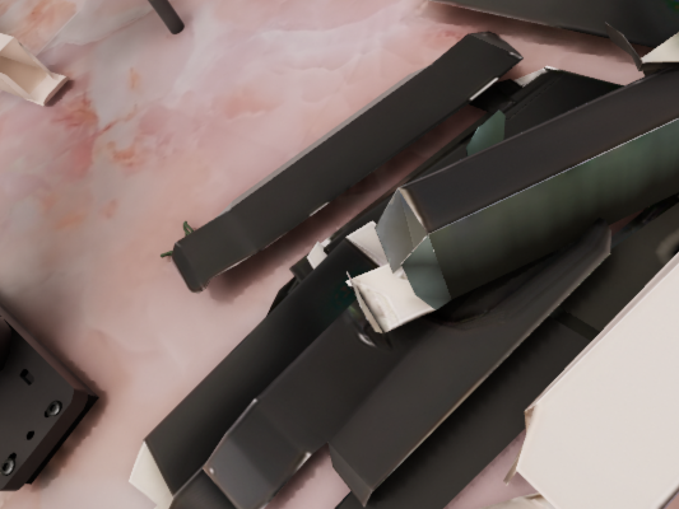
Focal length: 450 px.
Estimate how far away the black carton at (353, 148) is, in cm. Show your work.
Real span ≈ 25.2 cm
Edge pixels: (179, 273), (505, 41)
Span in pixels = √((505 - 179)² + (273 - 41)²) = 400 px
Distance from the camera = focal length · real span / span in pixels = 450 · 25.2 / 400 = 28.4 cm
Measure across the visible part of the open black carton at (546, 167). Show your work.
Real span ≈ 5.8 cm
Edge pixels: (527, 128), (579, 236)
Span in pixels = √((579 - 527)² + (236 - 128)²) = 120 px
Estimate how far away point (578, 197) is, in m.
0.204
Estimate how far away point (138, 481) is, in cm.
24.3
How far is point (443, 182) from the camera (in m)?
0.207
